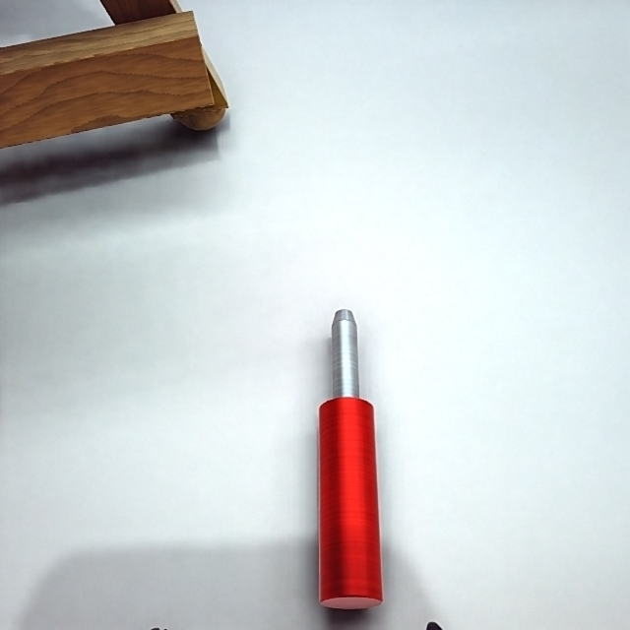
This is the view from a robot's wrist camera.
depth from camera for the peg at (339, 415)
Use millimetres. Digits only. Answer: 150
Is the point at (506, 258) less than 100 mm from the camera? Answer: No.
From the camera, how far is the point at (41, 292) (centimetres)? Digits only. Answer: 19
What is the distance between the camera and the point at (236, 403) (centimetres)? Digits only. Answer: 17
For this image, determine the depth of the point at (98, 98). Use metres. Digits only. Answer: 0.18
